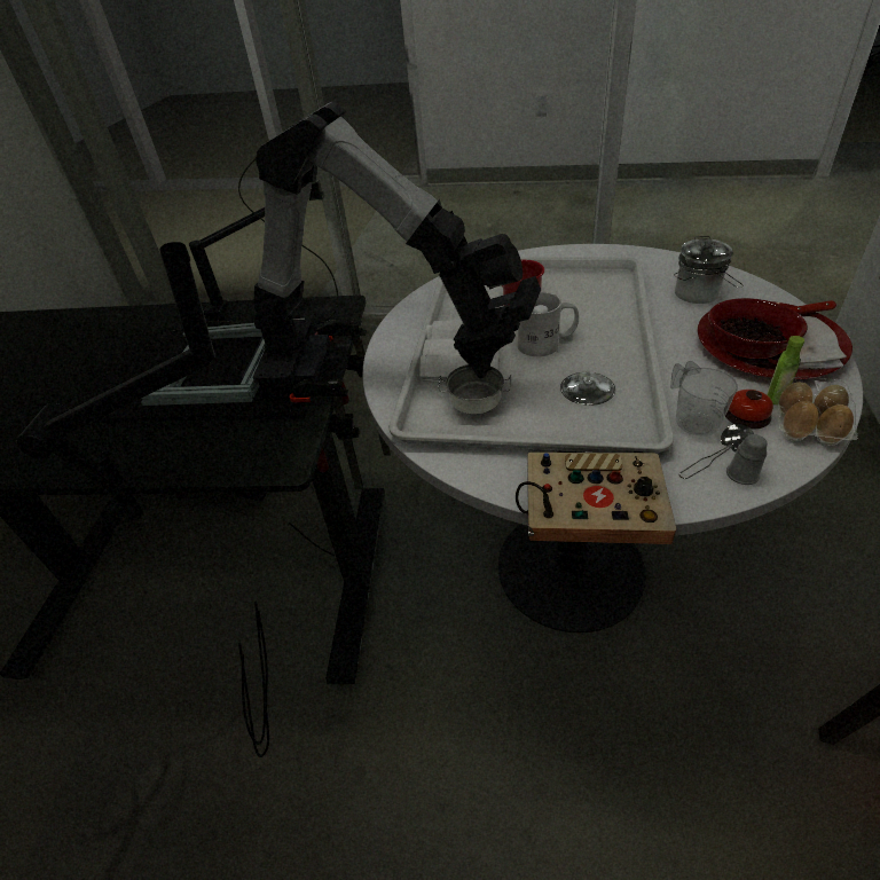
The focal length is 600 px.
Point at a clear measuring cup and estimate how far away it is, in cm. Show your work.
Position in the image: (714, 392)
Endpoints: (687, 433), (709, 367)
Size in pixels = √((709 - 687)² + (433 - 367)²) = 70 px
Real size ≈ 10.9 cm
Distance from the camera = focal length × real size / size in pixels = 600 × 10.9 / 70 = 93.4 cm
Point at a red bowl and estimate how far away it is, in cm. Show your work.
Position in the image: (798, 328)
Endpoints: (714, 328), (807, 328)
Size in pixels = 807 - 714 = 93 px
Real size ≈ 15.7 cm
Distance from the camera = focal length × real size / size in pixels = 600 × 15.7 / 93 = 101.3 cm
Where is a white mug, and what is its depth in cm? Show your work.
Position in the image: (539, 334)
Endpoints: (529, 355), (563, 302)
Size in pixels = √((563 - 529)² + (355 - 302)²) = 63 px
Real size ≈ 11.6 cm
Distance from the camera = focal length × real size / size in pixels = 600 × 11.6 / 63 = 110.5 cm
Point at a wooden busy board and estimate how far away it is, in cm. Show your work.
Position in the image: (603, 508)
Endpoints: (528, 497), (668, 497)
Size in pixels = 668 - 528 = 140 px
Real size ≈ 19.4 cm
Distance from the camera = focal length × real size / size in pixels = 600 × 19.4 / 140 = 83.1 cm
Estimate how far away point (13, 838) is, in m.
1.276
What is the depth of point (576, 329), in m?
1.203
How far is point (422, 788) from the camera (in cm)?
128.0
